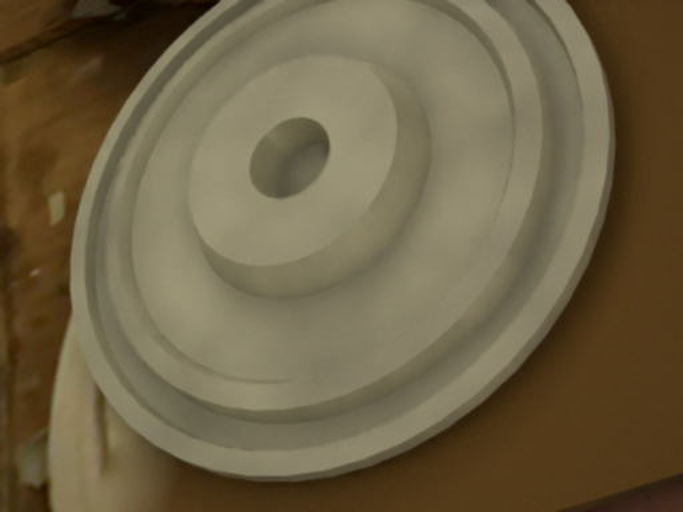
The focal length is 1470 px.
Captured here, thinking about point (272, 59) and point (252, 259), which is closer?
point (252, 259)

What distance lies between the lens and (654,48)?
311 millimetres

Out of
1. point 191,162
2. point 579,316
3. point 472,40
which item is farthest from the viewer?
point 191,162

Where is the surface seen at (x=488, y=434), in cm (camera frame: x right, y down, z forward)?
(2.9, 3.5, 29.1)

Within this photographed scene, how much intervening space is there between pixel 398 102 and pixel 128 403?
9.0 cm

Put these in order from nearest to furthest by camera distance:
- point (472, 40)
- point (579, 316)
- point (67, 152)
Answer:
point (579, 316)
point (472, 40)
point (67, 152)

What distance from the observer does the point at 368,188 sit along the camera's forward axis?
1.003ft

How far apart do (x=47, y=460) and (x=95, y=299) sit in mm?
39

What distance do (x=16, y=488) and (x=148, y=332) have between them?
5.2 centimetres

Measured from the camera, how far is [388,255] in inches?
12.10

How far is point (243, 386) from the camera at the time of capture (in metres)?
0.31

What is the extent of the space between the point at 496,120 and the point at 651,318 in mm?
55

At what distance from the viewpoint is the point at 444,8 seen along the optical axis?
329 millimetres

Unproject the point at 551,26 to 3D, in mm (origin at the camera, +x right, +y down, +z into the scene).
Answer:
(46, -50, 319)

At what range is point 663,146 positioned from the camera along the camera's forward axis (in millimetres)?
300

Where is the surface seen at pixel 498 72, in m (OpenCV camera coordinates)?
(0.034, -0.039, 0.316)

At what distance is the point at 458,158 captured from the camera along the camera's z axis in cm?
31.0

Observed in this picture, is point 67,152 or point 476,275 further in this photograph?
point 67,152

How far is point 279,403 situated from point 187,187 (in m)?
0.07

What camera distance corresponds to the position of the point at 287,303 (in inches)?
12.38

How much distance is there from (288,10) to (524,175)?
3.32 inches

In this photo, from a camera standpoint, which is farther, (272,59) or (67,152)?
(67,152)

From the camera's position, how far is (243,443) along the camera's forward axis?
1.022 ft
